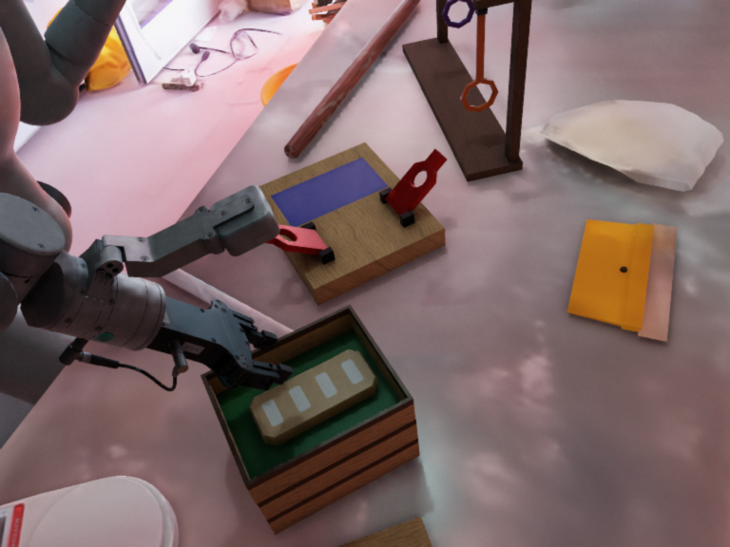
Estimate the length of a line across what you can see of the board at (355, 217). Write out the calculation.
Actual size ≈ 22.7 cm
Edge pixels: (281, 248), (435, 184)
Size in pixels = √((435 - 281)² + (248 - 184)²) = 167 px
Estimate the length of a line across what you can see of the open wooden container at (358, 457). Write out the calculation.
Actual size ≈ 17.2 cm
Edge pixels: (261, 512), (417, 429)
Size in pixels = √((417 - 261)² + (512 - 429)²) = 177 px
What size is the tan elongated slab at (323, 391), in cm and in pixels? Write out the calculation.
Actual size ≈ 12.7 cm
Edge pixels: (256, 426), (370, 368)
Size in pixels = √((370 - 256)² + (426 - 368)²) = 128 px
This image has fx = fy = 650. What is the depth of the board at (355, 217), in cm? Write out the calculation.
Distance = focal length × actual size / size in pixels = 650 × 22.7 / 167 = 88.4 cm
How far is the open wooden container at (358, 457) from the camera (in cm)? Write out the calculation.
Distance = focal length × actual size / size in pixels = 650 × 17.2 / 177 = 63.2 cm
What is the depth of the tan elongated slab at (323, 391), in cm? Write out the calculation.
Distance = focal length × actual size / size in pixels = 650 × 12.7 / 128 = 64.5 cm
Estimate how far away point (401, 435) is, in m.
0.65
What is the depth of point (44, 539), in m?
0.66
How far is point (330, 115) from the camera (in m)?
1.13
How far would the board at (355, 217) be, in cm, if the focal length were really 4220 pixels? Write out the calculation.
Distance = focal length × actual size / size in pixels = 4220 × 22.7 / 167 = 573.6 cm
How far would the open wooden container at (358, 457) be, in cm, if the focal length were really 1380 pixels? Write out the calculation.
Distance = focal length × actual size / size in pixels = 1380 × 17.2 / 177 = 134.1 cm
